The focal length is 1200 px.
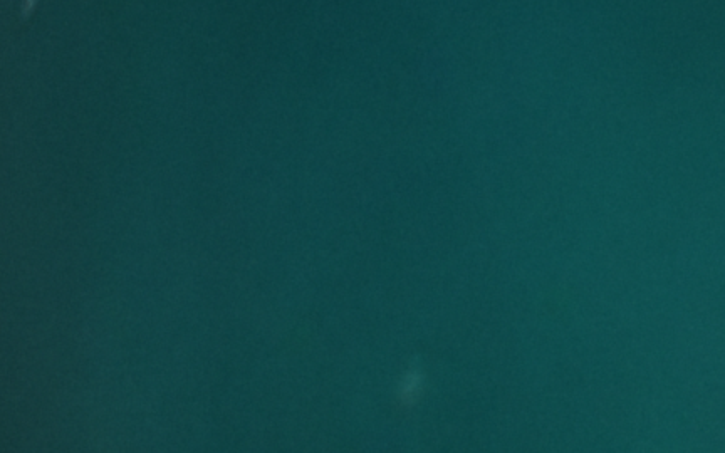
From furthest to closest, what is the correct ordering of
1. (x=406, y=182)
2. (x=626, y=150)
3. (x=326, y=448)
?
(x=326, y=448) > (x=406, y=182) > (x=626, y=150)

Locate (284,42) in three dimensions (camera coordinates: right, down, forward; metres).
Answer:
(-0.018, -0.042, 0.279)

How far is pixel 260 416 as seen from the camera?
0.299m

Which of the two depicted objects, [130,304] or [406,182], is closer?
[406,182]

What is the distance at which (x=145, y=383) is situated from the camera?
344 mm

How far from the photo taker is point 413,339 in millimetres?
251

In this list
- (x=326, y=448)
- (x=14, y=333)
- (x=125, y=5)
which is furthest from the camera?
(x=14, y=333)

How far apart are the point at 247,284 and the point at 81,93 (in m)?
0.098

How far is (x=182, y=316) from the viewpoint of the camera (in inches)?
12.79

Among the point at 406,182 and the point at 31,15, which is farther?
the point at 31,15

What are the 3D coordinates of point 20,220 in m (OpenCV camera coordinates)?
(-0.113, -0.002, 0.401)

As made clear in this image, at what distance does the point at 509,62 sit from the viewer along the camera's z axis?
0.735 ft

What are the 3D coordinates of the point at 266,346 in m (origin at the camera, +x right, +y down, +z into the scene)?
(-0.024, 0.029, 0.295)

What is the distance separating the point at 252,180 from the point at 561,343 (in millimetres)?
103

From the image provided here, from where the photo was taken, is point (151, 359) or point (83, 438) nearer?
point (151, 359)

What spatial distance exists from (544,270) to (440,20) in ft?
0.180

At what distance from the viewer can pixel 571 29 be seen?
0.695 ft

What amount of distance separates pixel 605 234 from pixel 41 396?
24.8cm

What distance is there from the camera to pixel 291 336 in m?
0.286

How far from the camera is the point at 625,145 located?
0.670 ft

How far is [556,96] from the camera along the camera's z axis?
8.49 inches

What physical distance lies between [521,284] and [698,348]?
0.134 ft

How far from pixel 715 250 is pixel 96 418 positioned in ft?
0.762
